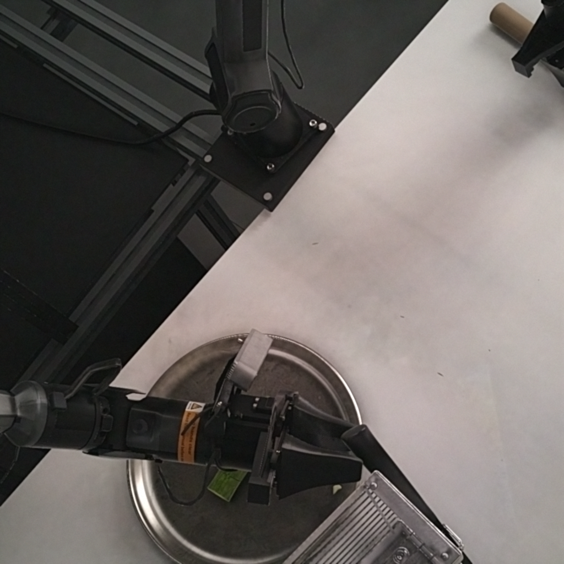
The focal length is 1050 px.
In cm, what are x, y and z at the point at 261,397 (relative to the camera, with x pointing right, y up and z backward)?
(-1.8, -10.5, -95.3)

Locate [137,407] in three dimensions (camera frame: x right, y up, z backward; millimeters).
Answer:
(-130, -114, -953)

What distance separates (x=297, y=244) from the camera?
1194 mm

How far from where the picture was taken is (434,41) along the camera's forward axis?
1240 mm

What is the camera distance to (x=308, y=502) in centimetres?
108.4

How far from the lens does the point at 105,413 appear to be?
0.944 meters

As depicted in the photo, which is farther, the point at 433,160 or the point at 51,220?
the point at 51,220

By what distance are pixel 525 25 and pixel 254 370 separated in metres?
0.546

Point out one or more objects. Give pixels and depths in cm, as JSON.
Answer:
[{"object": "black wire", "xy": [34, 121], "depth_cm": 137.4}, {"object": "rolling pin", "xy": [507, 22], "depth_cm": 119.5}]

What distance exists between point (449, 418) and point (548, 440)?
3.97 inches

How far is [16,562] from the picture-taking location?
3.770 ft

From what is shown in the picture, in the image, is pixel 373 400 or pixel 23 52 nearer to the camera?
pixel 373 400

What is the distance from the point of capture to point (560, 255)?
1.107m

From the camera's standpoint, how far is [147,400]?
0.962 metres

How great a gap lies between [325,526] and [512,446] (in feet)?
0.893

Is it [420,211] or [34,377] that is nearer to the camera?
[420,211]

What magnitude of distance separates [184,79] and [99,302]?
0.978 ft

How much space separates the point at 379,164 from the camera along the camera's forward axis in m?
1.202
